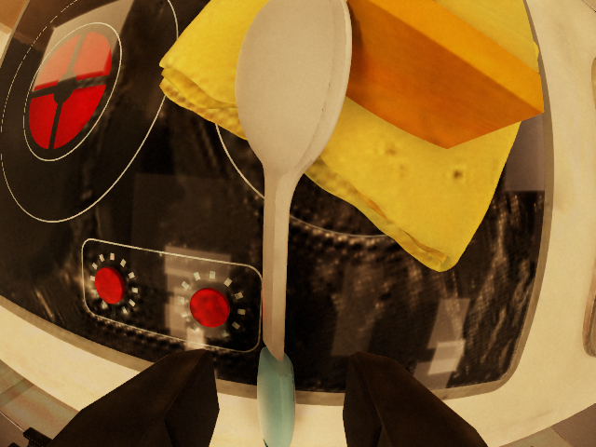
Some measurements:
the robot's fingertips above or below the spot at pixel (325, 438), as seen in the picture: Above.
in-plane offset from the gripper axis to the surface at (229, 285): Left by 1.4 centimeters, up by 2.6 centimeters.
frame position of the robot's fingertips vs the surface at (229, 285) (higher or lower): Lower.
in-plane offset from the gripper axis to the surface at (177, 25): Left by 3.6 centimeters, up by 11.2 centimeters.
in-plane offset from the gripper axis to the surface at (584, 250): Right by 13.8 centimeters, up by 3.1 centimeters.
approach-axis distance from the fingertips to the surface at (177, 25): 1.3 centimeters.
